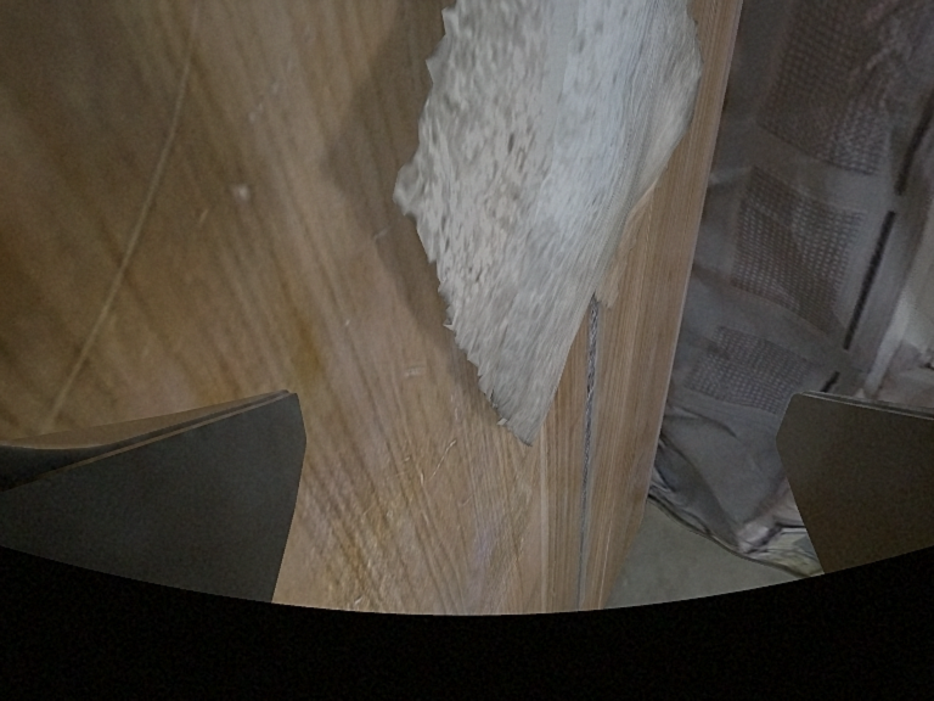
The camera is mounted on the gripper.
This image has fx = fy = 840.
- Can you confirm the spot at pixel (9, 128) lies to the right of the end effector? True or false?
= False
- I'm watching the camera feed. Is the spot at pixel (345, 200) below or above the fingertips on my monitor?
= Above
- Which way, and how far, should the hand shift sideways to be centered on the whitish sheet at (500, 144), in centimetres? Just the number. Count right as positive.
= -0.2
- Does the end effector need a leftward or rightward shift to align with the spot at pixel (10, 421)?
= left
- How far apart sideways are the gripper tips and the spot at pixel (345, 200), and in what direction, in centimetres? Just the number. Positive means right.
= -4.4
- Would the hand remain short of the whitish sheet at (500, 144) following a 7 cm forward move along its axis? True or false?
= True
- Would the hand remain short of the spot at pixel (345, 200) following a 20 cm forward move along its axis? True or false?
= False
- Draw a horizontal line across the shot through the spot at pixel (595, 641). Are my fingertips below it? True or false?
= False
